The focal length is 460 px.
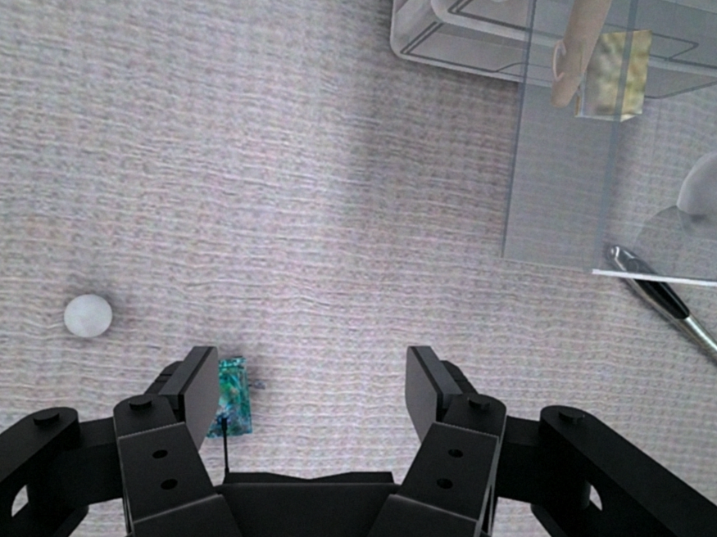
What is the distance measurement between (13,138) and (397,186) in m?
0.23

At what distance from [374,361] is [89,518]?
0.690 ft

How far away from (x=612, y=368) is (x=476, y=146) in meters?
0.22

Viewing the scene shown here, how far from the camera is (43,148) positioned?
248mm

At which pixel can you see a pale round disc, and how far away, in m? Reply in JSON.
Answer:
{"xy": [88, 318], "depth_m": 0.244}

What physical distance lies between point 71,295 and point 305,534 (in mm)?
253

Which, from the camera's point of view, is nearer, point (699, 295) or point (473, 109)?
point (473, 109)

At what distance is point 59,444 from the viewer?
9.0 cm

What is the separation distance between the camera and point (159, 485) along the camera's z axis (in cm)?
6.8

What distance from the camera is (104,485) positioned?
9.7 centimetres

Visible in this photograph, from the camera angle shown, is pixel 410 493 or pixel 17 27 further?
pixel 17 27

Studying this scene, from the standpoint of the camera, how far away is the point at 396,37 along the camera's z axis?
0.30 meters

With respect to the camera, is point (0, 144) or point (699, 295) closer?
point (0, 144)

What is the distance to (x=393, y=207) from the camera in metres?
0.32

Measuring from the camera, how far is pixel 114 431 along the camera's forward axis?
0.328 feet

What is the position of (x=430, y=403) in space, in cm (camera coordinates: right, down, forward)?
(1.9, 3.6, 12.2)

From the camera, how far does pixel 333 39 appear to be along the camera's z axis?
0.958ft

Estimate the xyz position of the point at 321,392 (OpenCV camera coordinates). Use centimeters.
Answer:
(-2.6, 8.6, 31.6)
